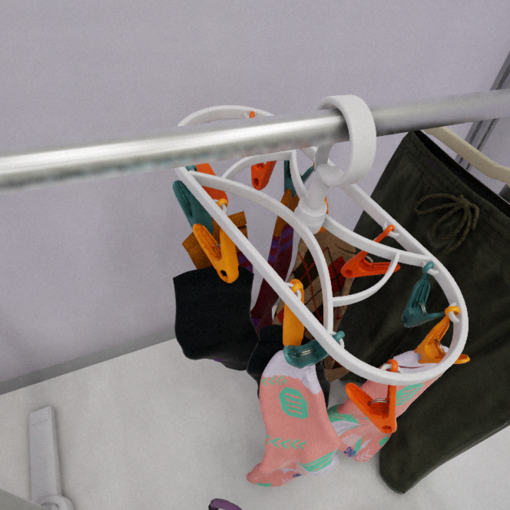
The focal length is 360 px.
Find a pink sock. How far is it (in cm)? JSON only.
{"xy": [302, 400], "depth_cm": 33.8}
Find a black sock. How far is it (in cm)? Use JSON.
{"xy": [199, 307], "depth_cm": 35.9}
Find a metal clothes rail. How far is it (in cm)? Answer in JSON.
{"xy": [270, 133], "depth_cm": 19.4}
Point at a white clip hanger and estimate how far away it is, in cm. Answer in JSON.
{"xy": [203, 197], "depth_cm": 28.1}
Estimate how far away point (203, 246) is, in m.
0.31
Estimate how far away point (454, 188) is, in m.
0.42
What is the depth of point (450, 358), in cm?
24.6
